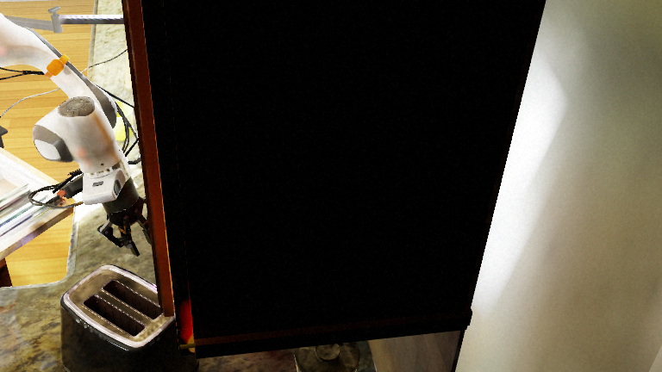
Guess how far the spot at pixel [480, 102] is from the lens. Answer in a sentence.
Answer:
The spot at pixel [480, 102] sits about 82.6 centimetres away.
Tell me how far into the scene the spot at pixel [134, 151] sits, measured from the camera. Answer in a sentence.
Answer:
That's 213.7 centimetres.
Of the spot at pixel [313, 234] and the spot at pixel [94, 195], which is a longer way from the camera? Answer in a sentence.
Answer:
The spot at pixel [94, 195] is further.
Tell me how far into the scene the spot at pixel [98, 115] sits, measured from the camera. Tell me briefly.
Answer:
148.2 centimetres or so.
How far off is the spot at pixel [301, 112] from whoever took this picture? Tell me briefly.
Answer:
Roughly 79.3 centimetres.
